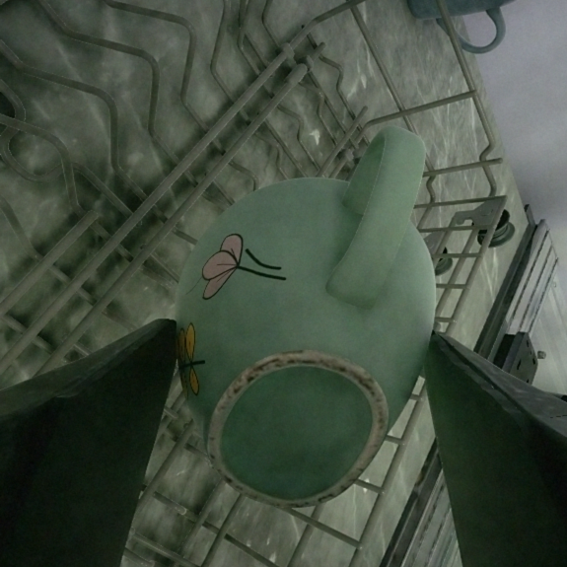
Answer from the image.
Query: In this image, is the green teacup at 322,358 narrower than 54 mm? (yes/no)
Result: no
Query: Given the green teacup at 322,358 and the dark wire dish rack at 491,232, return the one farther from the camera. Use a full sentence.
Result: Between the green teacup at 322,358 and the dark wire dish rack at 491,232, the more distant from the lens is the dark wire dish rack.
